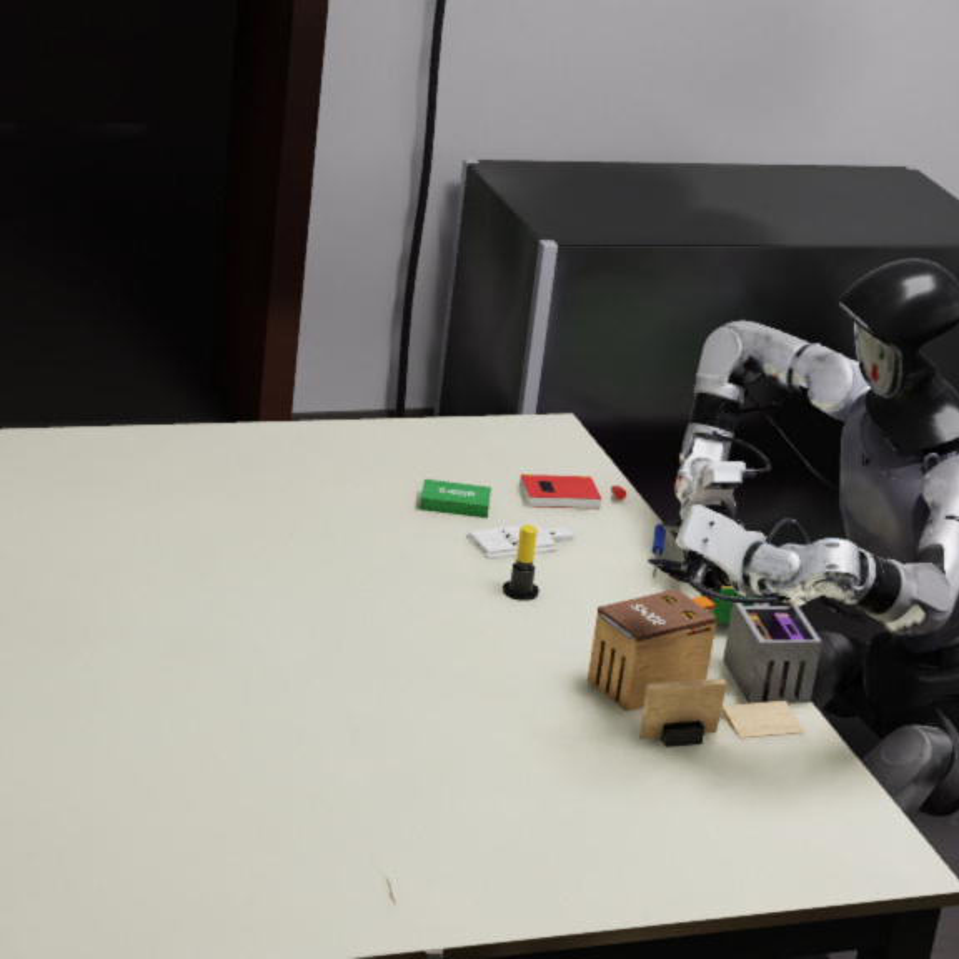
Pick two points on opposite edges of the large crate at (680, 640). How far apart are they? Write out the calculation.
Actual span ≈ 13.7 cm
Opposite edges: (593, 641), (710, 658)
Apparent span = √((710 − 593)² + (658 − 641)²) = 118 px
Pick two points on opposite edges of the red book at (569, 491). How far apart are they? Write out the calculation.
Actual span ≈ 10.2 cm
Opposite edges: (521, 490), (599, 492)
Apparent span = √((599 − 521)² + (492 − 490)²) = 78 px
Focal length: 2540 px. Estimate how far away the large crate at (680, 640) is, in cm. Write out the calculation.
Distance from the camera = focal length × actual span ÷ apparent span = 2540 × 13.7 ÷ 118 = 294.9 cm
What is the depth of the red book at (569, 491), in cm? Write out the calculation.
Distance from the camera = focal length × actual span ÷ apparent span = 2540 × 10.2 ÷ 78 = 332.2 cm
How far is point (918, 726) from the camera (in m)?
3.10
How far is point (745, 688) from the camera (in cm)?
291.5
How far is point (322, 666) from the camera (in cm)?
284.6
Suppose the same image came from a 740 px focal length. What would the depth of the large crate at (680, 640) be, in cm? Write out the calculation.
Distance from the camera = focal length × actual span ÷ apparent span = 740 × 13.7 ÷ 118 = 85.9 cm
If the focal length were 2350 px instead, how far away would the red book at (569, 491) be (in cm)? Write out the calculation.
Distance from the camera = focal length × actual span ÷ apparent span = 2350 × 10.2 ÷ 78 = 307.3 cm
